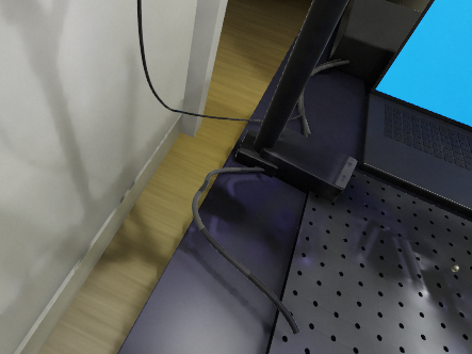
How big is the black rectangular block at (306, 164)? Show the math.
True size ≈ 12.4 cm
Opposite edges: (270, 148), (347, 183)
Size in pixels = √((347 - 270)² + (183 - 148)²) = 85 px
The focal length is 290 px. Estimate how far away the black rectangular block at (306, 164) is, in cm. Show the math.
Distance = focal length · true size / size in pixels = 290 · 12.4 / 85 = 42.3 cm
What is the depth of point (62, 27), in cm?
47.5
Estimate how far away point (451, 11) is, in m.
0.529
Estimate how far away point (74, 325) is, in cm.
94.2
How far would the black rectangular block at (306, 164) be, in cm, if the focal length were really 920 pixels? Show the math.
Distance = focal length · true size / size in pixels = 920 · 12.4 / 85 = 134.2 cm
